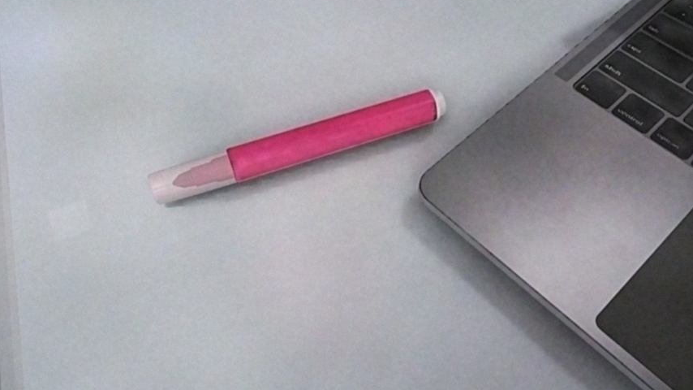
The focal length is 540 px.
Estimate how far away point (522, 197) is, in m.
0.209
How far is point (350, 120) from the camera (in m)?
0.224
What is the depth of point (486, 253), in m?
0.200
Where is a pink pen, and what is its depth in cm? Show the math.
Pixel: (385, 121)
Endpoints: (231, 165), (444, 100)
Size in the image = sqrt((444 - 231)**2 + (165 - 100)**2) = 223 px
Actual size ~ 9.5 cm
Depth = focal length * actual size / size in the image = 540 * 9.5 / 223 = 23.0 cm
